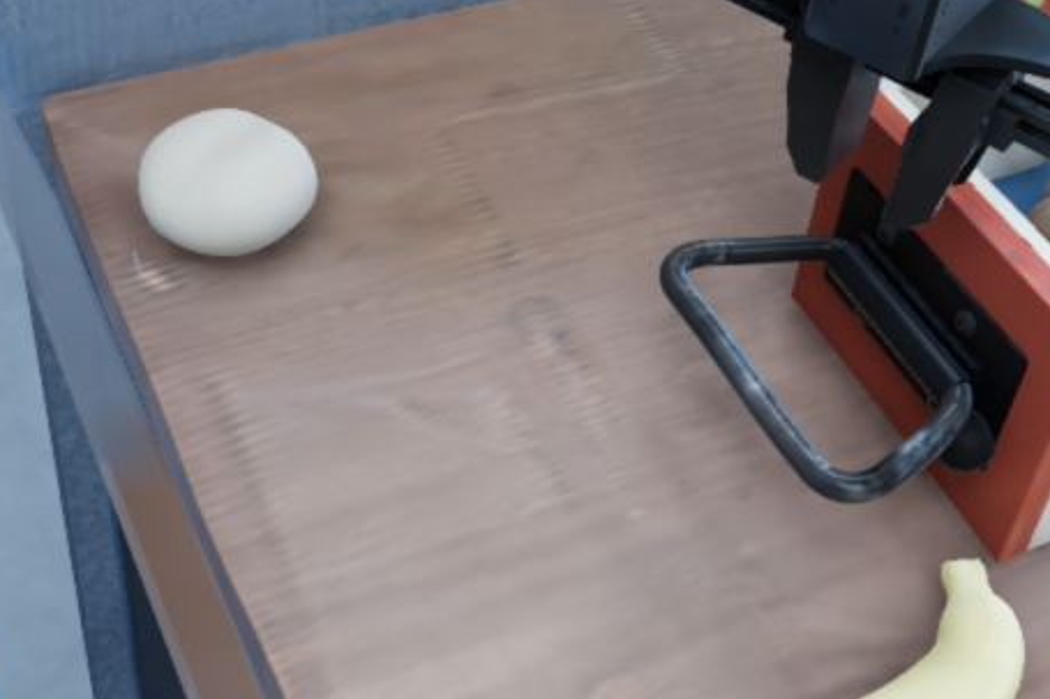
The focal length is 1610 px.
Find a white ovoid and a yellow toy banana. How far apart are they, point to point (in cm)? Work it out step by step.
White ovoid: at (218, 164), depth ≈ 50.1 cm
Yellow toy banana: at (977, 679), depth ≈ 39.7 cm
Gap across the image ≈ 24.6 cm
Depth gap = 50.1 − 39.7 = 10.4 cm
Distance = √(gap across the image² + depth gap²) = √(24.6² + 10.4²) = 26.7 cm
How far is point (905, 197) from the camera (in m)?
0.403
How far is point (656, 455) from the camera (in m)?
0.472
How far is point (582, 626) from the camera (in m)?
0.424
